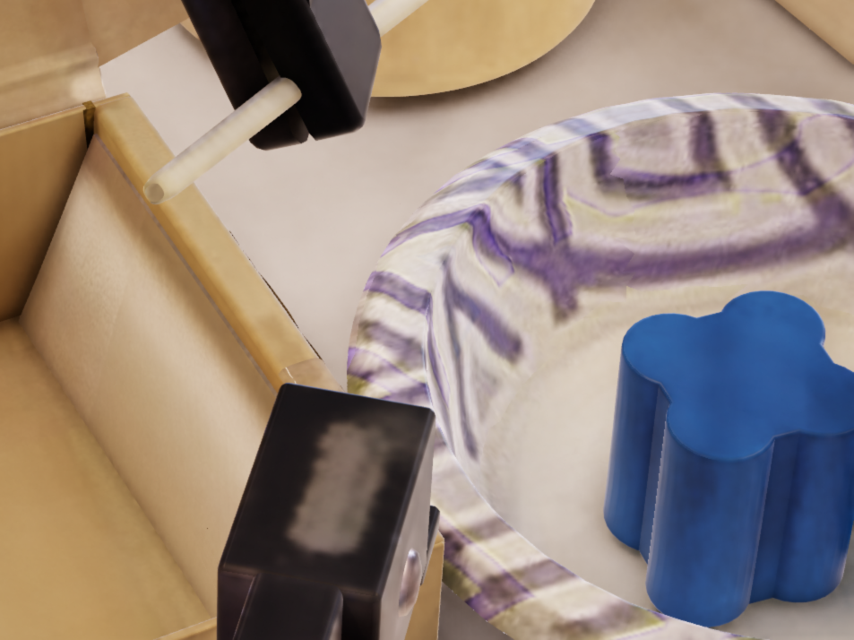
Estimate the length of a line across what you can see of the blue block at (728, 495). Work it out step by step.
Actual size ≈ 5.4 cm
Edge pixels: (728, 303), (728, 622)
Size in pixels = 622 − 303 = 319 px
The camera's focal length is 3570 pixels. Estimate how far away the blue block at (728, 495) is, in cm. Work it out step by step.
Depth = focal length × actual size / size in pixels = 3570 × 5.4 / 319 = 60.4 cm
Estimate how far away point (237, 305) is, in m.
0.593
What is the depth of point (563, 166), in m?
0.633
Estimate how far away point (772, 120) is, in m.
0.642
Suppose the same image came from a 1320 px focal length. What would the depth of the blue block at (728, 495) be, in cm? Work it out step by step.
Depth = focal length × actual size / size in pixels = 1320 × 5.4 / 319 = 22.3 cm
